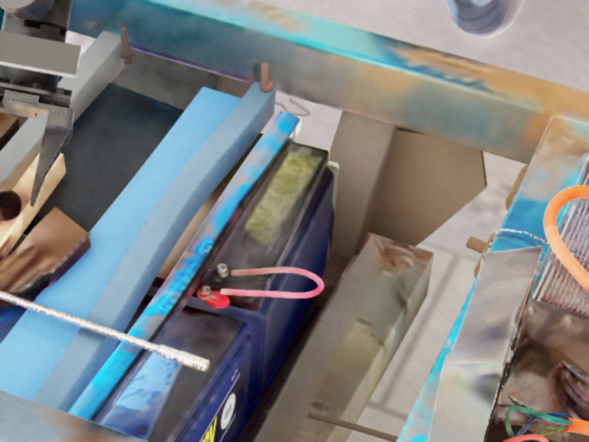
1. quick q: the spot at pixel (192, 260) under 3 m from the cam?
yes
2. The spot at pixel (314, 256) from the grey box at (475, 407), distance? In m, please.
0.54
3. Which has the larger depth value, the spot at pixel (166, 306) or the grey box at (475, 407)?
spot at pixel (166, 306)
